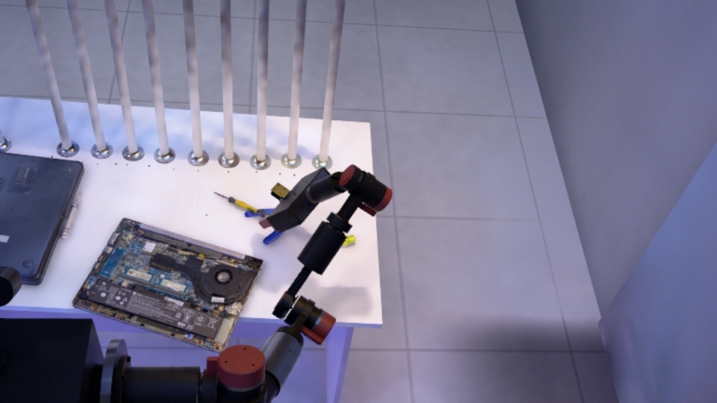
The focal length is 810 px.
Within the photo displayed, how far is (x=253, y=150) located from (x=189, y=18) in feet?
1.491

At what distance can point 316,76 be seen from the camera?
3718 millimetres

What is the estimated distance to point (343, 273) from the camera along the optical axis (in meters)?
1.802

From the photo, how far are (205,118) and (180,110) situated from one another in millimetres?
69

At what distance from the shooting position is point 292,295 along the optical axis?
1572 mm

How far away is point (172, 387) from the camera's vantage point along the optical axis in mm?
1244

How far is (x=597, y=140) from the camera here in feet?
10.287

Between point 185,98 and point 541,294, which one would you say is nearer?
point 541,294

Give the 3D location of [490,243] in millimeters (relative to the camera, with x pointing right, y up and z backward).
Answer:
(525, -169, -3214)

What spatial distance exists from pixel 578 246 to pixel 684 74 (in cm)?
96.4

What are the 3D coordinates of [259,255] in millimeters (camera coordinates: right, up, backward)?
(-222, -120, -1810)

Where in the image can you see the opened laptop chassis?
[156, 259]

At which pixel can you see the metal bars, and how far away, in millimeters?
(68,145), 1922 millimeters

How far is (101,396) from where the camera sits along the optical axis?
1188 mm

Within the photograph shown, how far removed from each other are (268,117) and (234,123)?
0.291ft

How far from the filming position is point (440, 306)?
9.854 ft

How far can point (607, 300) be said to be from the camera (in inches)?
118.07

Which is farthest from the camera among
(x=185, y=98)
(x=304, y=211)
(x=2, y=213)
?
(x=185, y=98)

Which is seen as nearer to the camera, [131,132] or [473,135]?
[131,132]
